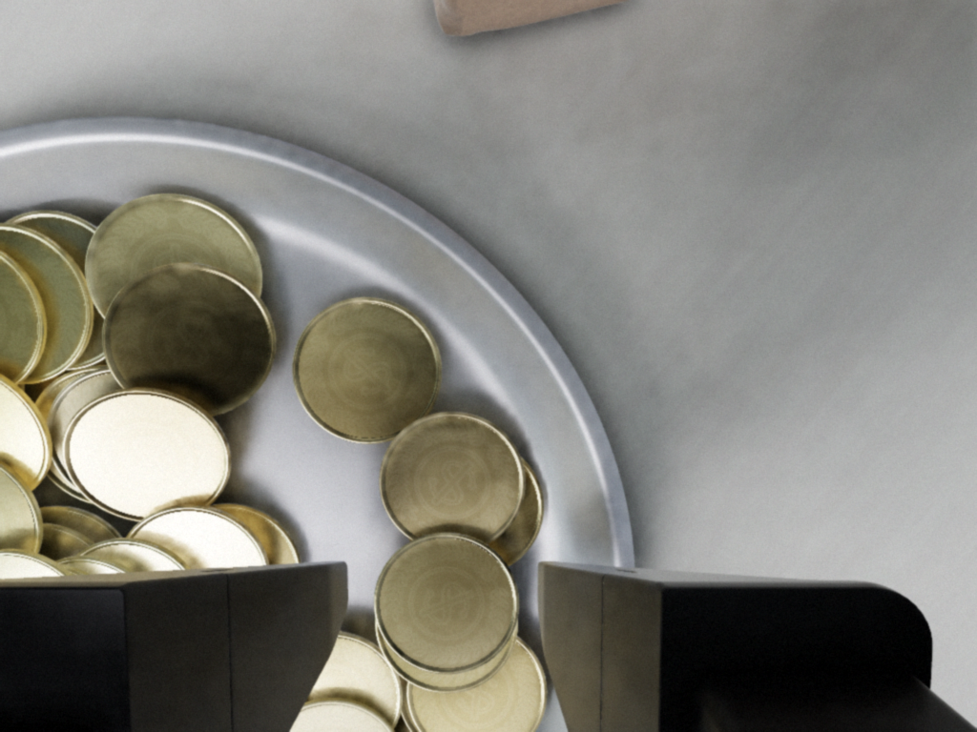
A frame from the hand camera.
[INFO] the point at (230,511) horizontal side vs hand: left
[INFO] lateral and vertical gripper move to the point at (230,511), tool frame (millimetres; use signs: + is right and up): [-50, 13]
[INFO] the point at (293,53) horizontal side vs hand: left
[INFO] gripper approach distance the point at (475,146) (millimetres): 9
